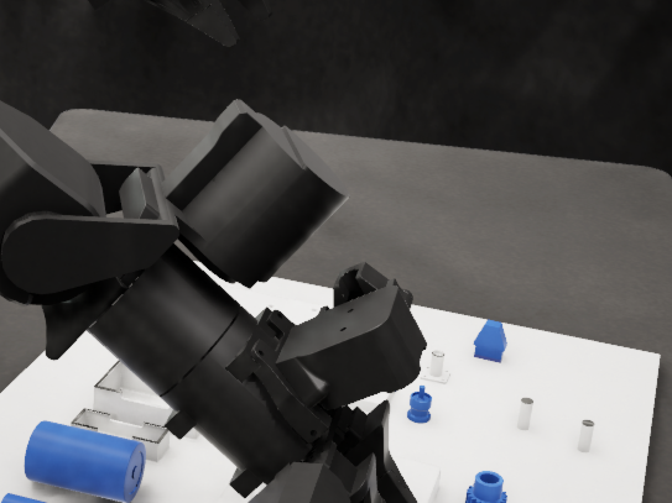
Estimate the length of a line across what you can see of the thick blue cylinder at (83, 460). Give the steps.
Actual size ≈ 6.5 cm
Opposite edges: (27, 447), (143, 474)
Apparent size = sqrt((143 - 27)^2 + (474 - 447)^2) = 119 px
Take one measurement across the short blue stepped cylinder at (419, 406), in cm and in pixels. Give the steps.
Actual size ≈ 2.4 cm
Opposite edges: (418, 423), (421, 385)
Apparent size = sqrt((421 - 418)^2 + (423 - 385)^2) = 38 px
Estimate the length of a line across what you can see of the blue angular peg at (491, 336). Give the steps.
Actual size ≈ 2.8 cm
Opposite edges: (486, 359), (495, 321)
Apparent size = sqrt((495 - 486)^2 + (359 - 321)^2) = 39 px
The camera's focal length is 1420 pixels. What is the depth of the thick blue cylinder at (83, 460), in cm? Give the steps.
Depth = focal length * actual size / apparent size = 1420 * 6.5 / 119 = 77.6 cm
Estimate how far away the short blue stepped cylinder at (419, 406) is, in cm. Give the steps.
Depth = focal length * actual size / apparent size = 1420 * 2.4 / 38 = 89.7 cm
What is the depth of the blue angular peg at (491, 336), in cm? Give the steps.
Depth = focal length * actual size / apparent size = 1420 * 2.8 / 39 = 101.9 cm
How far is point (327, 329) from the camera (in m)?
0.642
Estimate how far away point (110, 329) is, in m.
0.635
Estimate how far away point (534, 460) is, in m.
0.843
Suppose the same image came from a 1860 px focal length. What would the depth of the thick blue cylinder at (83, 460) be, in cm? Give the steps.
Depth = focal length * actual size / apparent size = 1860 * 6.5 / 119 = 101.6 cm
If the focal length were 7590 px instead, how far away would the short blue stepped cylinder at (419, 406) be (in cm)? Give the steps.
Depth = focal length * actual size / apparent size = 7590 * 2.4 / 38 = 479.4 cm
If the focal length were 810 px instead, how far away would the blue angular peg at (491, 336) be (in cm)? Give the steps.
Depth = focal length * actual size / apparent size = 810 * 2.8 / 39 = 58.2 cm
